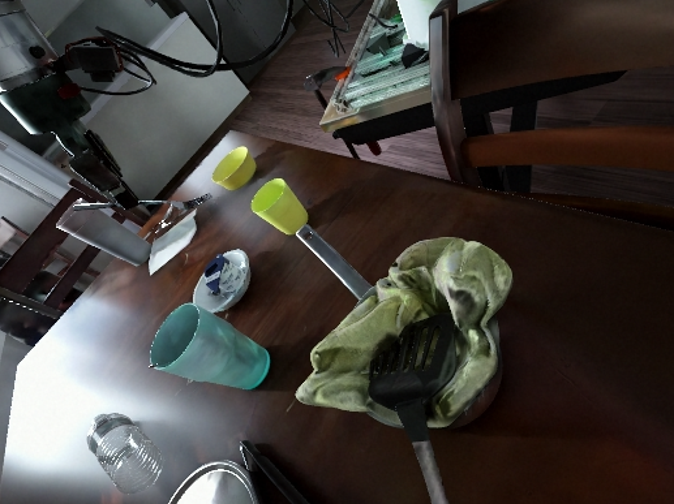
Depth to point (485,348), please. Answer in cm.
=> 25 cm
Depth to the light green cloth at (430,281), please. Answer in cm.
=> 32 cm
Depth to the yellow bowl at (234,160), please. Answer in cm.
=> 93 cm
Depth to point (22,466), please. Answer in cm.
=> 71 cm
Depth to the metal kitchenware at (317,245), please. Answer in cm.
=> 43 cm
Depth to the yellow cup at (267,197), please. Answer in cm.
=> 64 cm
